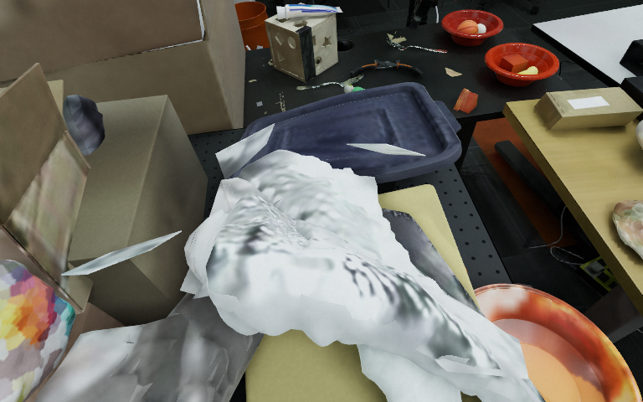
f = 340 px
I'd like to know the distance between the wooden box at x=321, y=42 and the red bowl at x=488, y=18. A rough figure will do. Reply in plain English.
Looks like 54 cm.
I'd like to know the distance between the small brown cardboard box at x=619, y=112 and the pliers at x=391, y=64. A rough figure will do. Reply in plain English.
Looks like 54 cm.
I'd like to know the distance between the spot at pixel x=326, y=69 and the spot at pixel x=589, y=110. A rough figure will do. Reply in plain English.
Looks like 66 cm.
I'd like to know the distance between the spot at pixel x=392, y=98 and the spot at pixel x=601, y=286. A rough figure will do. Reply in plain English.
Looks like 118 cm.
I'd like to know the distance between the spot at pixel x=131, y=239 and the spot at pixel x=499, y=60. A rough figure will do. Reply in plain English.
Looks like 100 cm.
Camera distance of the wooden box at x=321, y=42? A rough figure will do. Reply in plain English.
Roughly 95 cm from the viewpoint.
